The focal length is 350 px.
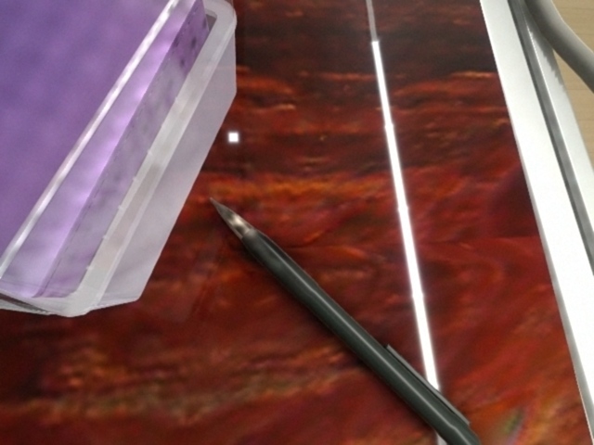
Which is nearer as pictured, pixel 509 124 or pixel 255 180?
pixel 255 180

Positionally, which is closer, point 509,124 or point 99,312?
point 99,312

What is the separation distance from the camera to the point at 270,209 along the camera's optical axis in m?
0.15

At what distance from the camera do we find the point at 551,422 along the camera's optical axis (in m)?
0.14

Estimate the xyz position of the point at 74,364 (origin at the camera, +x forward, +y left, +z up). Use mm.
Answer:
(128, 81, -52)

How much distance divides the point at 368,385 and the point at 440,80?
6.14 inches

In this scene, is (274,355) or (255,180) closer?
(274,355)

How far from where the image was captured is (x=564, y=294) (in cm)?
16.3

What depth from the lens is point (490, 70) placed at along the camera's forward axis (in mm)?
195

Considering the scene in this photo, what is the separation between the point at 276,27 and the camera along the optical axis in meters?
0.18

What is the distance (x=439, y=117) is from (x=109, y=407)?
7.57 inches

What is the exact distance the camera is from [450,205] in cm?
16.7

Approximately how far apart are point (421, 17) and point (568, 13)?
1605 mm

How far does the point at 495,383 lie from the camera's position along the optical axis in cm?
14.6

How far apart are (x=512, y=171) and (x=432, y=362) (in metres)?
0.10

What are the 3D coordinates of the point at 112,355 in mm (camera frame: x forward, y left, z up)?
(131, 68, -49)

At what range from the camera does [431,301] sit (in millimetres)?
152
